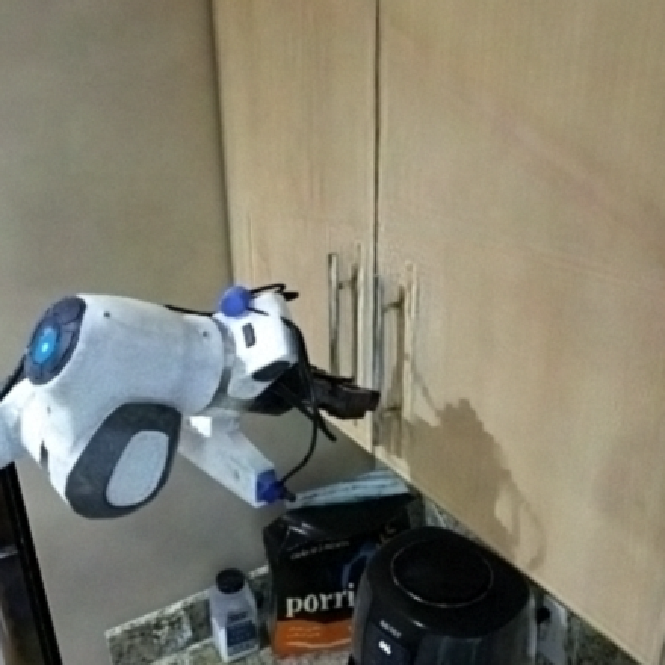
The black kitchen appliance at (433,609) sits 97.3 centimeters from the camera.
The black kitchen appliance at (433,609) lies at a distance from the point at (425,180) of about 62.5 centimeters.
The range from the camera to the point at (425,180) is 67.3 centimeters.
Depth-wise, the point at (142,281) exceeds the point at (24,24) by 18.1 centimeters.
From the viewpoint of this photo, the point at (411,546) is 108.1 centimeters away.
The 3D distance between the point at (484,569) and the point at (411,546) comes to 11.8 centimeters.
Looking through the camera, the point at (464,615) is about 96.1 centimeters away.
